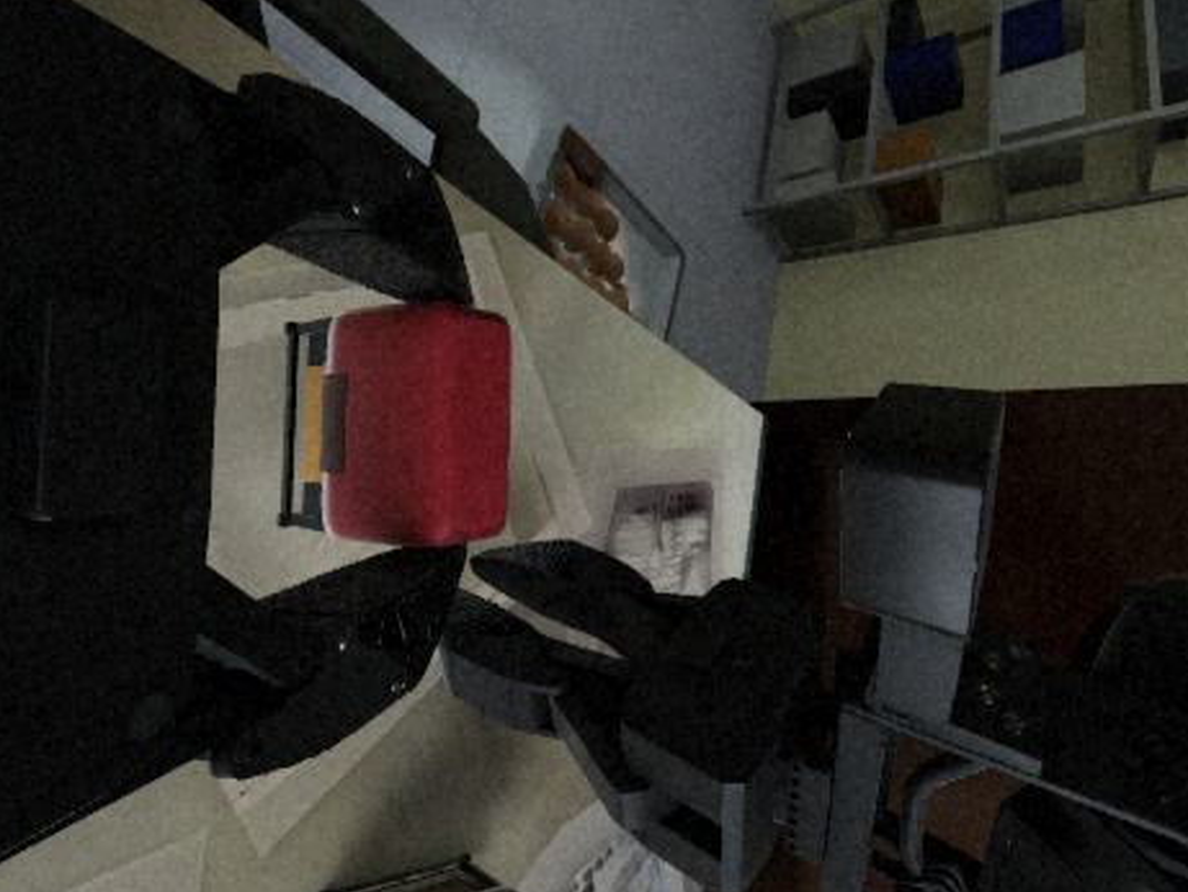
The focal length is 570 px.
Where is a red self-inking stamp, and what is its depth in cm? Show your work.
Location: (421, 403)
Endpoints: (392, 545), (397, 304)
Size in the image = sqrt((397 - 392)^2 + (545 - 304)^2) = 241 px
Real size ≈ 6.7 cm
Distance from the camera = focal length * real size / size in the image = 570 * 6.7 / 241 = 15.8 cm
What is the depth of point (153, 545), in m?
0.063
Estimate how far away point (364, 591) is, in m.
0.132
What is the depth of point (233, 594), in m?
0.089
